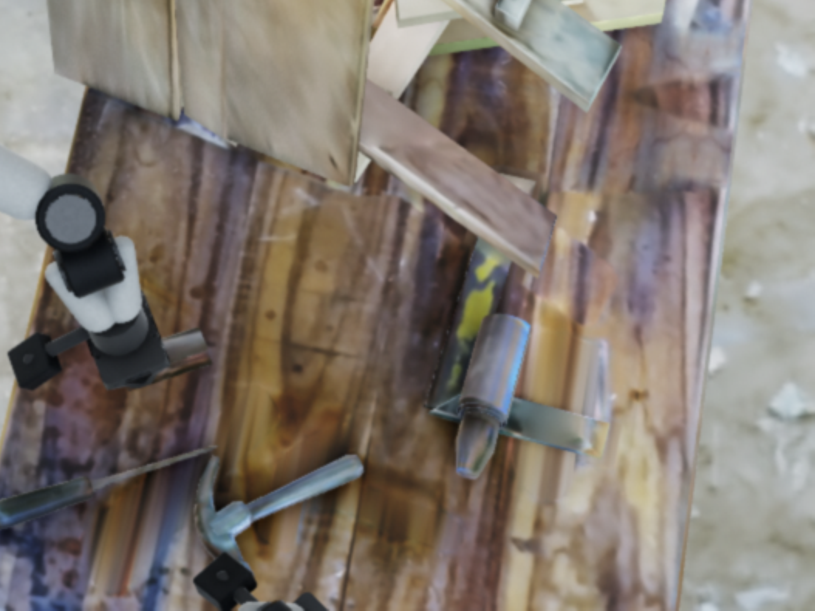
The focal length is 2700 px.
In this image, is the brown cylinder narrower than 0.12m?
yes

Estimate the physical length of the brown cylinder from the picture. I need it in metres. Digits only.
0.17

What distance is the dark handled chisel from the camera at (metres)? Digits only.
2.69

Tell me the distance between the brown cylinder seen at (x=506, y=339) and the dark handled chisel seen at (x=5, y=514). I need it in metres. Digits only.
0.53

